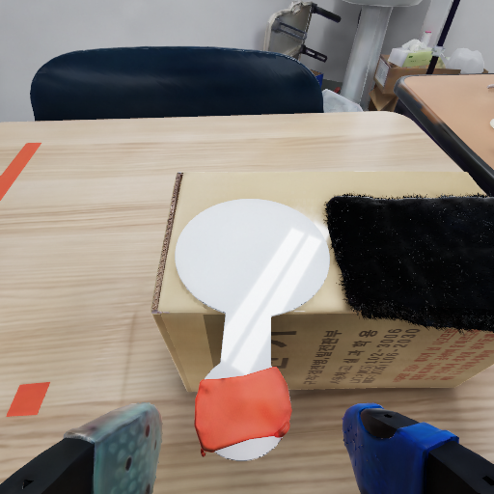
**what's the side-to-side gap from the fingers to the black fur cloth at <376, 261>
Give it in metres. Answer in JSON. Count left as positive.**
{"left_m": -0.055}

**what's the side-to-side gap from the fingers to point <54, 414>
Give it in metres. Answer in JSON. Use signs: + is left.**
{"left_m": 0.120}

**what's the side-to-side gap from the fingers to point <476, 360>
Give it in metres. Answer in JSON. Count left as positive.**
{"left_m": -0.120}

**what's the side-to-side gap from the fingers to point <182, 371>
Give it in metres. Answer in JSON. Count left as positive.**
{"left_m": 0.038}

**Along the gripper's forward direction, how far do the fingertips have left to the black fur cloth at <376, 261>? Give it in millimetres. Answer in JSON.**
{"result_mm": 46}

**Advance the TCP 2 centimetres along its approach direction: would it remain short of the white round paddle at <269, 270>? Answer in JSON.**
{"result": true}

